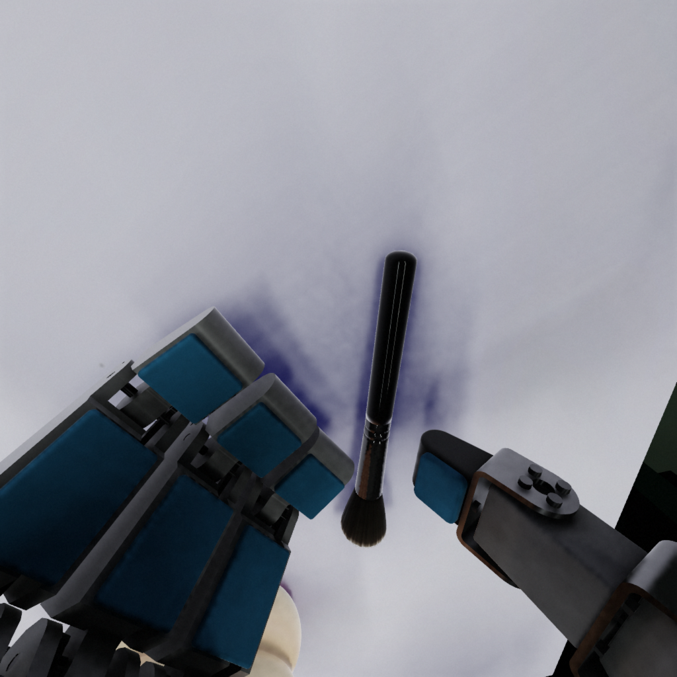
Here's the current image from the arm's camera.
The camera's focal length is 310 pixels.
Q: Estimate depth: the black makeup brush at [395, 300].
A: About 11.1 centimetres.
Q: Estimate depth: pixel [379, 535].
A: About 15.6 centimetres.
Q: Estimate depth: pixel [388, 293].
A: About 11.1 centimetres.
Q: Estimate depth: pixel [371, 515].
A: About 15.1 centimetres.
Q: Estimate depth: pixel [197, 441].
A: About 10.3 centimetres.
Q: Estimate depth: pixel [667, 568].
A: About 7.3 centimetres.
